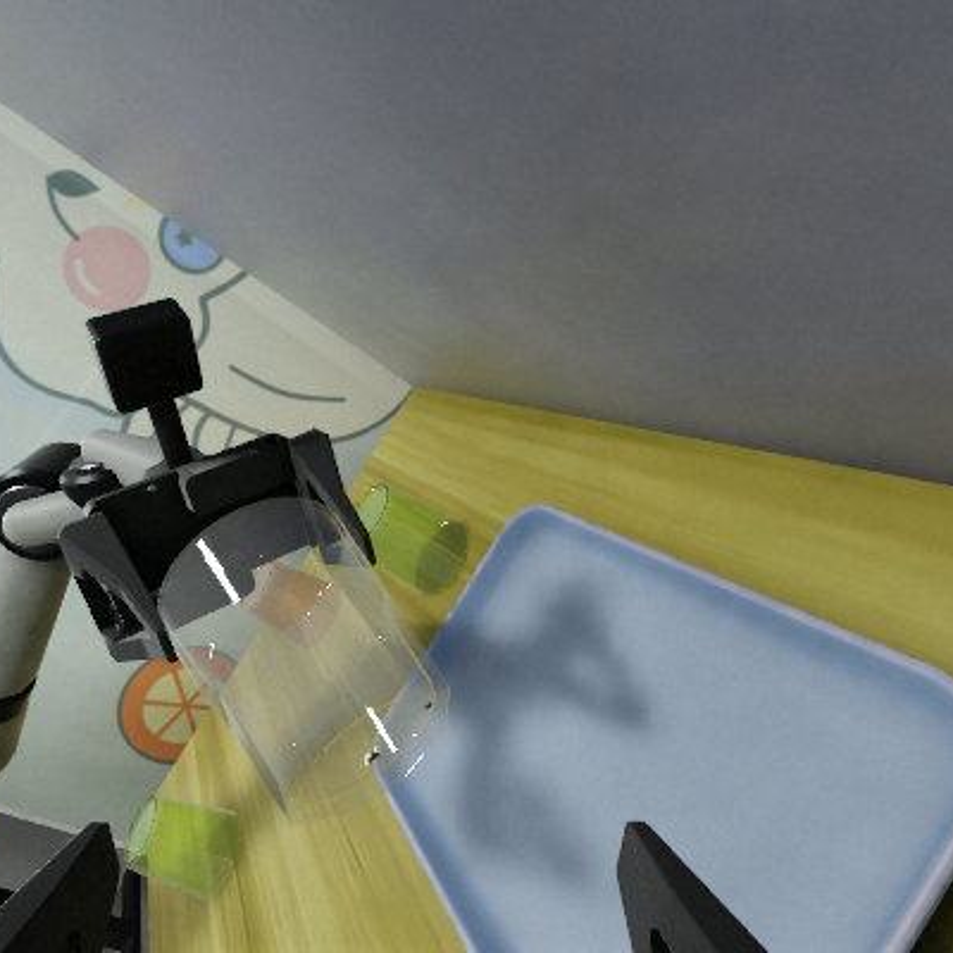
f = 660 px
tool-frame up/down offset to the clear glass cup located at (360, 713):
4 cm down.
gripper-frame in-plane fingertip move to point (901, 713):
19 cm right and 7 cm down.
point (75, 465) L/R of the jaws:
Left.
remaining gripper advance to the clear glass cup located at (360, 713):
7 cm.
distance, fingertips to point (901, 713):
23 cm.
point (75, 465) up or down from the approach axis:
Down.
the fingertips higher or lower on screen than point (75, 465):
Lower.
